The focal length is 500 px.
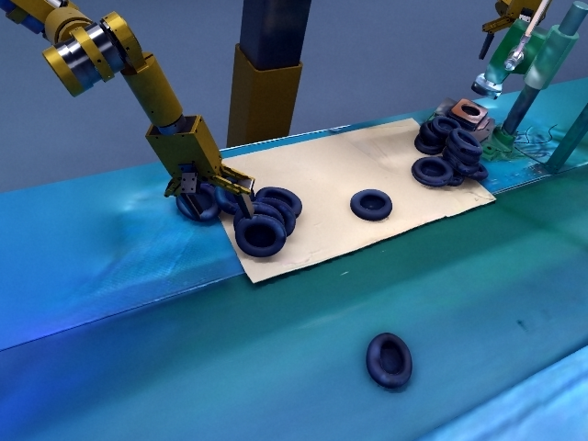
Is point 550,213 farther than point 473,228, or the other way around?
point 550,213

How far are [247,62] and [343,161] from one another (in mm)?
458

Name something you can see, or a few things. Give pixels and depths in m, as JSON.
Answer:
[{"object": "ear cushion", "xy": [260, 238], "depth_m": 0.981}]

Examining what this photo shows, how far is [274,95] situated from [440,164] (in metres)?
0.56

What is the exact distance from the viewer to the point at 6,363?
775 millimetres

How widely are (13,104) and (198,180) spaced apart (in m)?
1.90

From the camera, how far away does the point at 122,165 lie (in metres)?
2.13

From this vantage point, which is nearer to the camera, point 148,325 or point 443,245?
point 148,325

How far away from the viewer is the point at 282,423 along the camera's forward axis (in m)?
0.79

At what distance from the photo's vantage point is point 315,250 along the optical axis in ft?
3.35

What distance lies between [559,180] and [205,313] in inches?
39.68

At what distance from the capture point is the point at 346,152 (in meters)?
1.25

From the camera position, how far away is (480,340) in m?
0.95

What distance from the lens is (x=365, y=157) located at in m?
1.25

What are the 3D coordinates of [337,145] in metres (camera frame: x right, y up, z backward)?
(0.110, 0.188, -1.265)

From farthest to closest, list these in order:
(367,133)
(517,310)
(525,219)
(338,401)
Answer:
1. (367,133)
2. (525,219)
3. (517,310)
4. (338,401)

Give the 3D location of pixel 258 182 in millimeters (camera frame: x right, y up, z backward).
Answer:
(-79, 85, -1127)

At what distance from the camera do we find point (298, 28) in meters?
1.39
